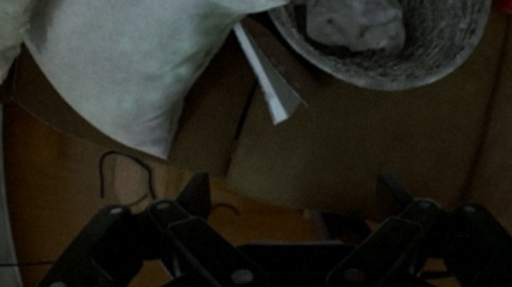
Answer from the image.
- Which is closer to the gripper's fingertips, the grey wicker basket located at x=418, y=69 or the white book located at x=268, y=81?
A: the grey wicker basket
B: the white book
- B
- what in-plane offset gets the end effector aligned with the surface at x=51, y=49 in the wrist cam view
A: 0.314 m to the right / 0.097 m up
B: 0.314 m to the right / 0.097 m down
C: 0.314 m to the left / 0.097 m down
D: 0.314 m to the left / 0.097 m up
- D
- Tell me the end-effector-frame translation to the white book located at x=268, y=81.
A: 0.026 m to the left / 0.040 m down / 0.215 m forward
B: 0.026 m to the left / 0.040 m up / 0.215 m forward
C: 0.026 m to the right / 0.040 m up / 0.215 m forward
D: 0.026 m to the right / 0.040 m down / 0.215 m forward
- B
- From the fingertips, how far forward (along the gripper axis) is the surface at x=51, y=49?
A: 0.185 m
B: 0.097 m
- A
